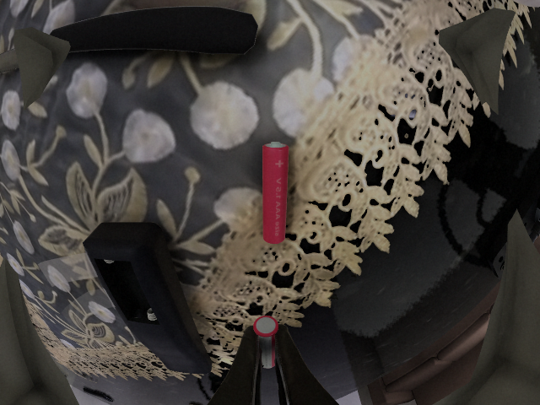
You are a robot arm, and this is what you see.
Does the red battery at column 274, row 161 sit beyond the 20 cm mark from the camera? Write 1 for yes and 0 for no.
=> 0
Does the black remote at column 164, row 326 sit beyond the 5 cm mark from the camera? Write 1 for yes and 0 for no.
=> 1
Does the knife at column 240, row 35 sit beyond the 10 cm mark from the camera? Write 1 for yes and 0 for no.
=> 0
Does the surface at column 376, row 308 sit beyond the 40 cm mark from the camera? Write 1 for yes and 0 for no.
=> 0
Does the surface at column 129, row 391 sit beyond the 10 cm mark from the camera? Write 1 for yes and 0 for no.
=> 1
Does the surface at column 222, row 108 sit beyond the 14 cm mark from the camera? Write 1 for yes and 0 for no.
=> 0
